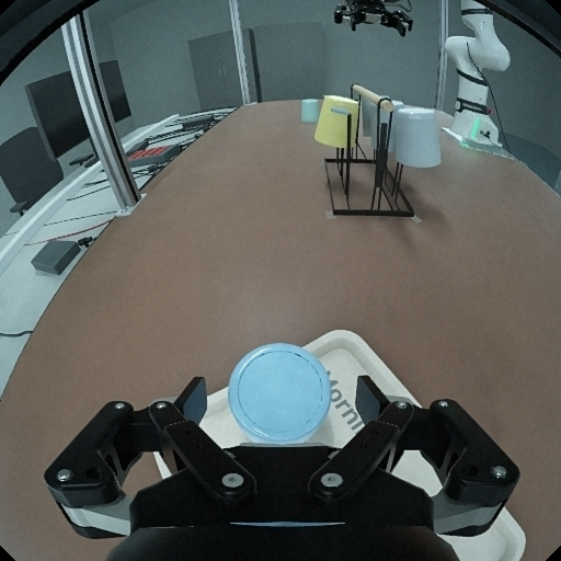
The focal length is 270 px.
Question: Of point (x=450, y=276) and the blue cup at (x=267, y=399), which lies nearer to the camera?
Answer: blue cup at (x=267, y=399)

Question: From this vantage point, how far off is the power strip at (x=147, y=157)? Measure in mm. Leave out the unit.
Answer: 708

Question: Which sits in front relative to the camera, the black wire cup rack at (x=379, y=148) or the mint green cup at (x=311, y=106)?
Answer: black wire cup rack

